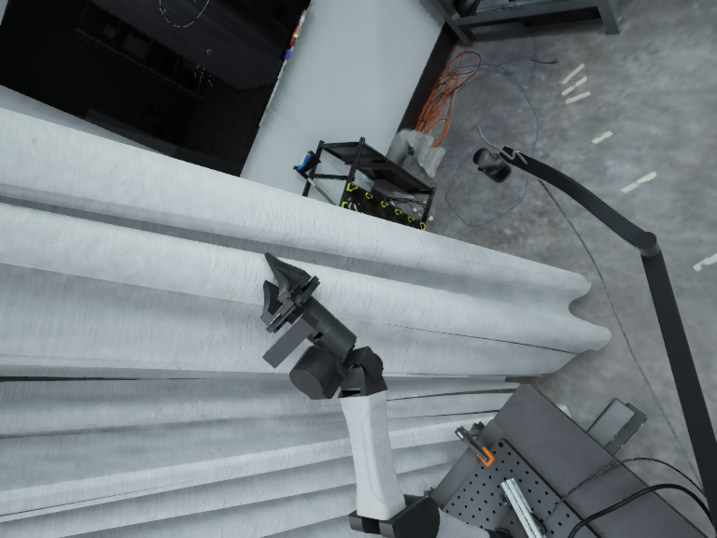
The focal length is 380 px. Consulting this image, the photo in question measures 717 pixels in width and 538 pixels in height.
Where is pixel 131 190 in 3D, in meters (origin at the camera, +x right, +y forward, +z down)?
(-0.309, 0.521, -0.107)

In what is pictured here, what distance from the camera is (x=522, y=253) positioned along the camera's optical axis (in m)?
1.815

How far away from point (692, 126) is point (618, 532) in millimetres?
1505

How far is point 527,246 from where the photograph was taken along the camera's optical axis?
5.931 feet

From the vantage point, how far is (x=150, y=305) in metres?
0.653

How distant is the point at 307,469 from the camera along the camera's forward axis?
897 mm

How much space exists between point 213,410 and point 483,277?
76.2cm

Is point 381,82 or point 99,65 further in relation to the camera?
point 381,82

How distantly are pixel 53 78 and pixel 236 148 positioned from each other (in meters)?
0.666

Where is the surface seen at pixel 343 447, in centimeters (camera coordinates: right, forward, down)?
(-3.5, 86.5, 40.3)

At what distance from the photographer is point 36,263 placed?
475mm

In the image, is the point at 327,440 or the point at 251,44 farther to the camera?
the point at 251,44

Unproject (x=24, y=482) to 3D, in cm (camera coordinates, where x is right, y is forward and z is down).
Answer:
(-49.5, 57.0, 31.6)

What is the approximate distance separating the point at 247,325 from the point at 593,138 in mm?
1733

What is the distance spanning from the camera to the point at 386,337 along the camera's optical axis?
971mm

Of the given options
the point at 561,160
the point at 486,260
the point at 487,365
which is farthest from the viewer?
the point at 561,160

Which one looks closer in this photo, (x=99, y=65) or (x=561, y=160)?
(x=99, y=65)

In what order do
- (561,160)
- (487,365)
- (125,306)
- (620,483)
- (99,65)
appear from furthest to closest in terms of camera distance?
(561,160) > (99,65) > (487,365) > (620,483) > (125,306)

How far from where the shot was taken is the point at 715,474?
46.3cm

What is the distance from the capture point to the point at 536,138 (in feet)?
6.211

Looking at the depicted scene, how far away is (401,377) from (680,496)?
0.997 metres

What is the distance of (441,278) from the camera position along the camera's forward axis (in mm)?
1104

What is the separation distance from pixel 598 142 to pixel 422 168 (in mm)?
948
